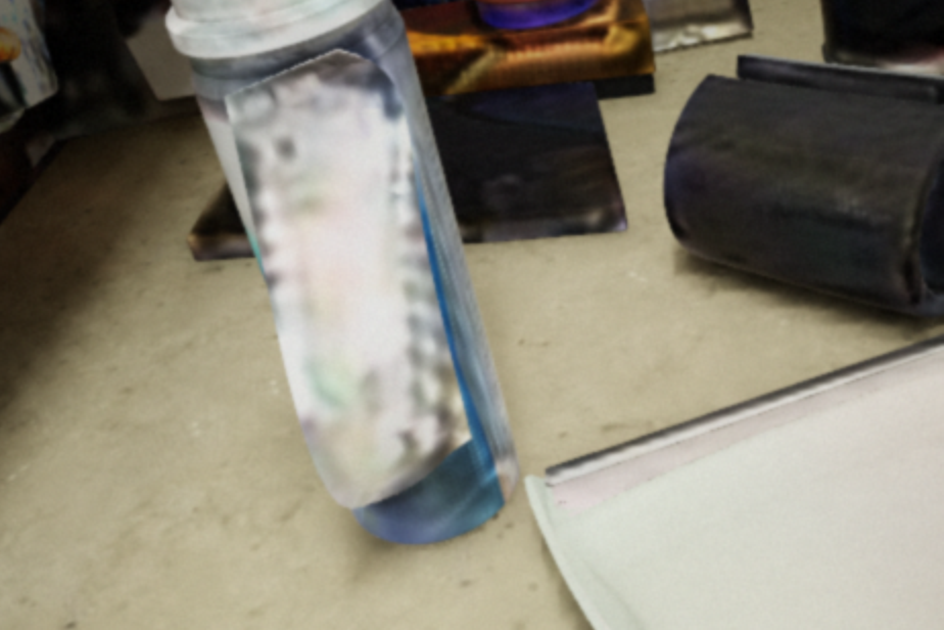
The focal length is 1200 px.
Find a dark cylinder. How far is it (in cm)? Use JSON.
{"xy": [793, 183], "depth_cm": 46.4}
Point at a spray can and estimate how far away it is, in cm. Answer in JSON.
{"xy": [407, 356], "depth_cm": 38.4}
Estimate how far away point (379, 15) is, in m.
0.353
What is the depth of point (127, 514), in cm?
50.2
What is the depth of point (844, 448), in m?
0.422
